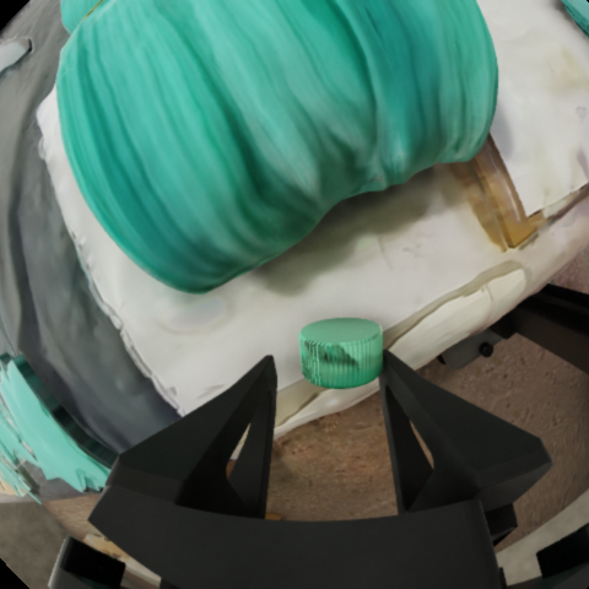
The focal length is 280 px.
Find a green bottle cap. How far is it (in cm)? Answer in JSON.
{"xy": [336, 362], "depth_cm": 8.9}
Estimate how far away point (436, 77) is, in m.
0.052
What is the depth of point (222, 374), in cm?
13.0
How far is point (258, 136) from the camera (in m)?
0.058
